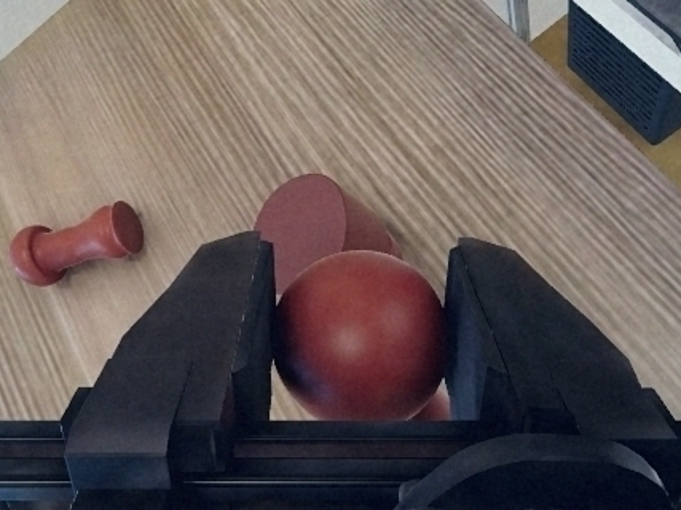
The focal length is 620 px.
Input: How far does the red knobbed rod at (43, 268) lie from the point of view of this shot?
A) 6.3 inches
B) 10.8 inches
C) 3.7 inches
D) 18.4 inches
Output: B
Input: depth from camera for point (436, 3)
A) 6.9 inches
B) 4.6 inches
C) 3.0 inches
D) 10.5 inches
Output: D
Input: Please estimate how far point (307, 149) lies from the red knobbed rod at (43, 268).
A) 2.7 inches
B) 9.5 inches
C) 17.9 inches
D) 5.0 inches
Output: D
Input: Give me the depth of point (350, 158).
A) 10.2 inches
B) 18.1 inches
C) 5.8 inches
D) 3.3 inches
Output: A
